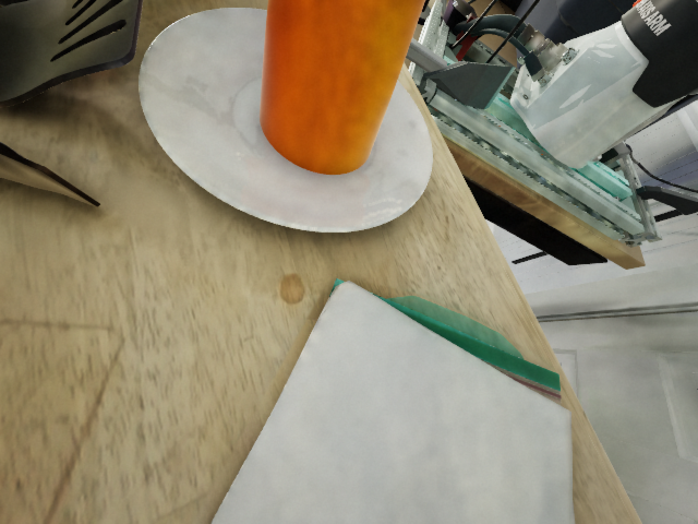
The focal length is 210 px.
Input: Work out how far the green zip bag at x=425, y=313 is from the camera's viewpoint.
Output: about 5.0 in
Input: The spot at x=502, y=225 or the white plate at x=207, y=104, farther from camera?
Output: the spot at x=502, y=225
Input: Determine whether the spot at x=485, y=365 is located at a distance greater than 7.3 in from the camera. True or false?
Output: false
Input: Can you tell how far the spot at x=208, y=60 is from the camera?
Output: about 5.0 in
Input: Can you tell how far the spot at x=416, y=246 is from the camera?
Output: about 5.7 in
Input: Tell me how far it is between the white plate at x=207, y=104 and the green zip bag at x=425, y=313.
Output: about 6.8 in
